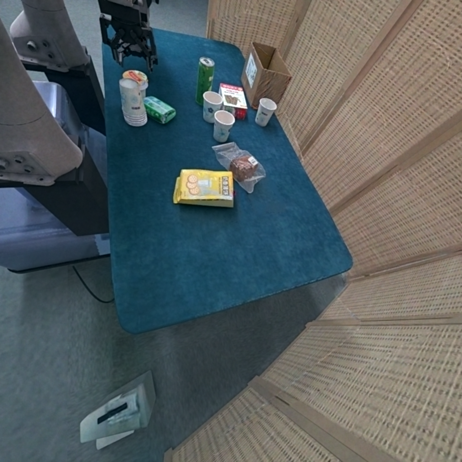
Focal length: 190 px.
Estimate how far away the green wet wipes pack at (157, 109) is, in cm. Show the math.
True size ≈ 7.6 cm
Edges: (152, 118), (162, 101)
Apparent size = √((162 - 152)² + (118 - 101)²) = 20 px
Depth = focal length · true size / apparent size = 190 · 7.6 / 20 = 72.2 cm
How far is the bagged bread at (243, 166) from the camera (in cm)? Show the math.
True size ≈ 17.7 cm
Edges: (222, 144), (257, 181)
Apparent size = √((257 - 222)² + (181 - 144)²) = 51 px
Depth = focal length · true size / apparent size = 190 · 17.7 / 51 = 65.9 cm
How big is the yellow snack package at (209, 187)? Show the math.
True size ≈ 18.6 cm
Edges: (175, 185), (233, 189)
Apparent size = √((233 - 175)² + (189 - 185)²) = 58 px
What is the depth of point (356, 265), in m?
1.382
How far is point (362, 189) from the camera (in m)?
1.184
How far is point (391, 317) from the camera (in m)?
0.815
